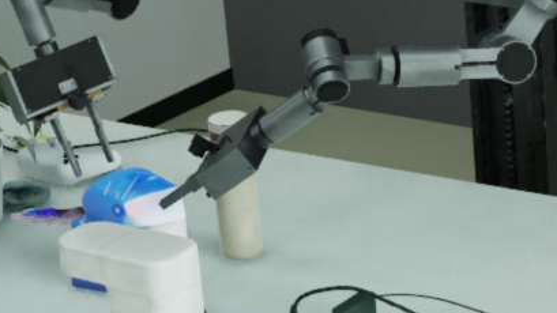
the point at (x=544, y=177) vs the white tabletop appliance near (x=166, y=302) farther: the point at (x=544, y=177)
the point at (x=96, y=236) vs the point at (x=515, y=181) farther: the point at (x=515, y=181)
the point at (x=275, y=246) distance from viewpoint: 3.87 m
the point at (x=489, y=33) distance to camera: 3.67 m
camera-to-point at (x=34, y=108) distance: 3.75 m
